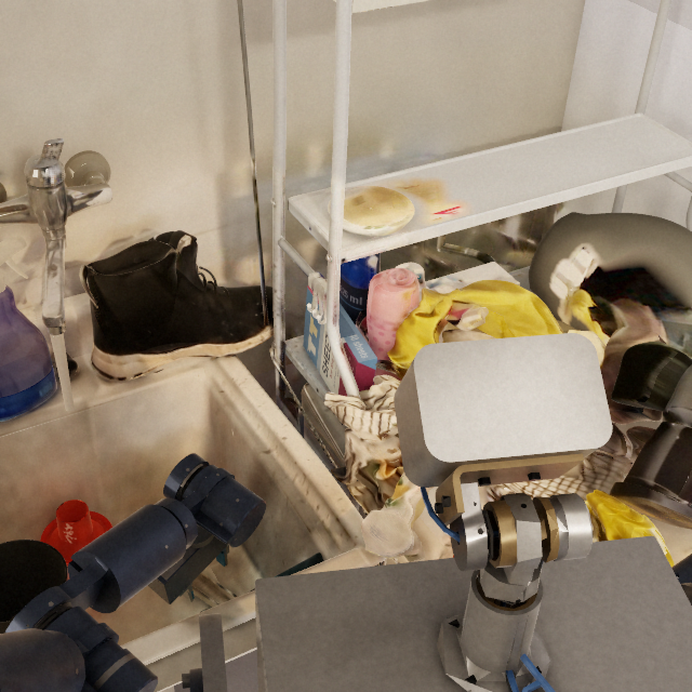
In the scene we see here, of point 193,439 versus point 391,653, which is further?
point 193,439

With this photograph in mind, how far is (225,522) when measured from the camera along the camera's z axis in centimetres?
114.7

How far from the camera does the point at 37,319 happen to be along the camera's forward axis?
1475 millimetres

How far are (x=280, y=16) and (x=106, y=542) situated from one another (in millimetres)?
636

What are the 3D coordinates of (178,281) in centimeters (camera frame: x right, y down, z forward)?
(-23.9, -9.2, 144.1)

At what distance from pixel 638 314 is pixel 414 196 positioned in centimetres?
36.9

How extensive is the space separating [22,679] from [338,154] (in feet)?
2.151

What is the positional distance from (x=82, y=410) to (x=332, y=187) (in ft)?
1.723

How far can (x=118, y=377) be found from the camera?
4.846 ft

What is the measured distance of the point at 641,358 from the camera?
1.347 m

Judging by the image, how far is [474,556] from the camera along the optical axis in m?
0.552

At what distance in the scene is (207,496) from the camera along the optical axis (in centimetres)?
115.8

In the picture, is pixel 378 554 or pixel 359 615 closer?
pixel 359 615

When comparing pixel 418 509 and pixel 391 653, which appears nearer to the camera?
pixel 391 653

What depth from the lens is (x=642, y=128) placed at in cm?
156.4

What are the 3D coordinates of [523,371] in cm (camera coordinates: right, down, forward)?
(10.1, 1.4, 57.0)

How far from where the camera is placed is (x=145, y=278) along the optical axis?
4.551 ft
